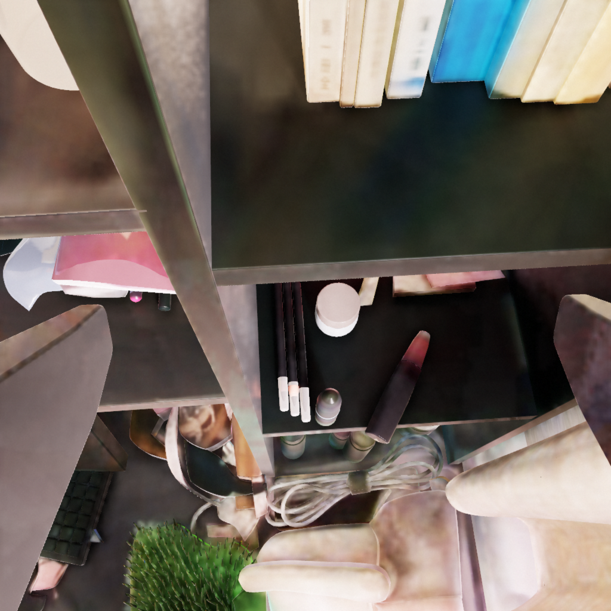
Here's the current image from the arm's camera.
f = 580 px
What left-right and up-down translation of the end effector aligns it with the makeup pencil @ (281,351), leaving depth alone?
Answer:
2.3cm left, 23.1cm down
What left-right and up-down translation of the end effector aligns it with the surface at (562,31), leaving depth alone?
Answer:
8.7cm right, 4.6cm up
What lateral offset do the fingertips have to make up to be aligned with the surface at (104,277)?
Answer:
13.0cm left
Are the gripper and the surface at (324,3) aligned to within 4cm? Yes or no?
Answer:
no
